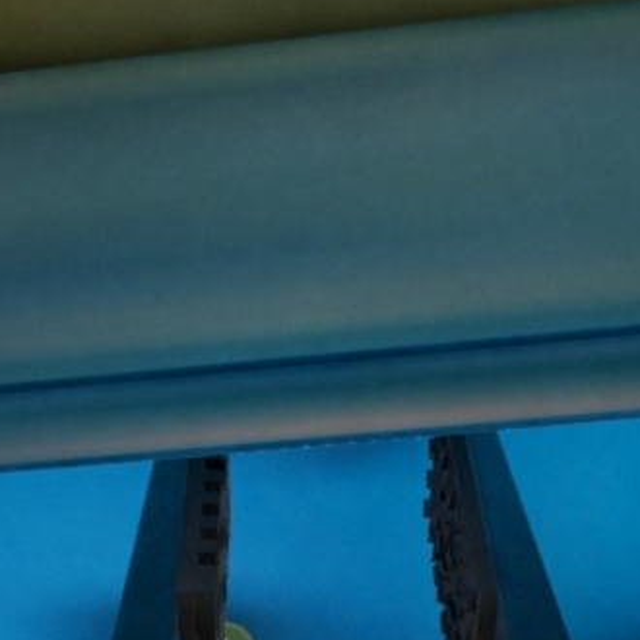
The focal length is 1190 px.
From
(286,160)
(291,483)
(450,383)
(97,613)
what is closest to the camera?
(450,383)

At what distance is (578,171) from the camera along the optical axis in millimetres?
127

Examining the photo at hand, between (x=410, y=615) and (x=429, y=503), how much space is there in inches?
4.17

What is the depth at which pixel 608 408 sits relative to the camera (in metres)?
0.108

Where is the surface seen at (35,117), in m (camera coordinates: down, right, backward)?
(-0.025, -0.035, -0.145)

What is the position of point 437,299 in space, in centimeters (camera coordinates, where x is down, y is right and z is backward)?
(-0.2, 1.1, -11.7)

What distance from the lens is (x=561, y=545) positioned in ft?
0.782

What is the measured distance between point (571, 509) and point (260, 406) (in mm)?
131

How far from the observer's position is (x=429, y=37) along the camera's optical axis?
14.6cm

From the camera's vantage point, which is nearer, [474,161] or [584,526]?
[474,161]

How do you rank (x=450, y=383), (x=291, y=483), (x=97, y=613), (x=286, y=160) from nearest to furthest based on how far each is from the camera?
(x=450, y=383)
(x=286, y=160)
(x=291, y=483)
(x=97, y=613)

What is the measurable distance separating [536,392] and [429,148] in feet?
0.115

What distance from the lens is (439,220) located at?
4.90 inches

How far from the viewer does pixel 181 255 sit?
0.125 m

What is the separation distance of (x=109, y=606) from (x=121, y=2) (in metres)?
0.147

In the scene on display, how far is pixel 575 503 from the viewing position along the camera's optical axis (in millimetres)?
227

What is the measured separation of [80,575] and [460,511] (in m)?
0.126

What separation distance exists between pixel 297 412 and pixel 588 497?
0.129 m

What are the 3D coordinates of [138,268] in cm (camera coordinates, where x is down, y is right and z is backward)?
(-0.5, -1.9, -12.5)

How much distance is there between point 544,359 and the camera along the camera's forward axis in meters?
0.112

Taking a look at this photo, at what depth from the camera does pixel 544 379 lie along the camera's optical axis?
111mm

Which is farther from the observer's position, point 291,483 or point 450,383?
point 291,483
